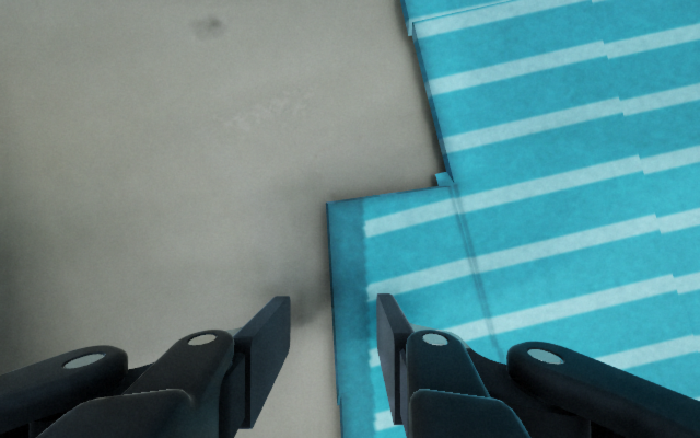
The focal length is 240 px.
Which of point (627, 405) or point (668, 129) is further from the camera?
point (668, 129)

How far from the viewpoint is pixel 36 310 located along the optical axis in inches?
4.11

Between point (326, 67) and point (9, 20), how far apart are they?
14.7 centimetres

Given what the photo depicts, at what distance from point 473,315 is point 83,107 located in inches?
7.65

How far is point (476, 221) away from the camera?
0.334 feet

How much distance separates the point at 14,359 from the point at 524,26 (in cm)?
26.5

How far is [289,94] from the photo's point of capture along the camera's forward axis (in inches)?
4.27

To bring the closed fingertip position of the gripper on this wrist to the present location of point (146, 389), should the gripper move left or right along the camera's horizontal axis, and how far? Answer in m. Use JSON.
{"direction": "left", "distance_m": 0.023}

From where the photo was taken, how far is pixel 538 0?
0.346ft

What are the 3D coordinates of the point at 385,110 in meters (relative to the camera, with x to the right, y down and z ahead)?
(0.016, -0.049, 0.108)

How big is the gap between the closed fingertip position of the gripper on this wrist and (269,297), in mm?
31

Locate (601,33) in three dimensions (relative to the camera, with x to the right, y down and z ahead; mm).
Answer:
(110, -82, 105)

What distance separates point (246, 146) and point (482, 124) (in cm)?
10.4

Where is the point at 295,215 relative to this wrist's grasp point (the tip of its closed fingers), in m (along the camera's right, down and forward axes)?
(-0.018, -0.041, 0.011)

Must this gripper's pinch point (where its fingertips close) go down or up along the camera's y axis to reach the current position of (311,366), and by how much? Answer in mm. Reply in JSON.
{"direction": "down", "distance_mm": 24}

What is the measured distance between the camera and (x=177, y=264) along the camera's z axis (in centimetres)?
10.5

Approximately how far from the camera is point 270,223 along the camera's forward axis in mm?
106

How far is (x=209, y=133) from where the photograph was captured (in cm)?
10.8

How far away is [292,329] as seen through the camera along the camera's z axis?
0.343 ft

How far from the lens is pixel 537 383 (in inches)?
1.57

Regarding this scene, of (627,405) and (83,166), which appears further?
(83,166)

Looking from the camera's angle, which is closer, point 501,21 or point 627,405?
point 627,405

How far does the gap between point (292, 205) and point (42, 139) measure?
0.116 meters

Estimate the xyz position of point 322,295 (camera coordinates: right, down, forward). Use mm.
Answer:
(-12, 33, 105)

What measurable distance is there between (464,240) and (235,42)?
13.5 centimetres
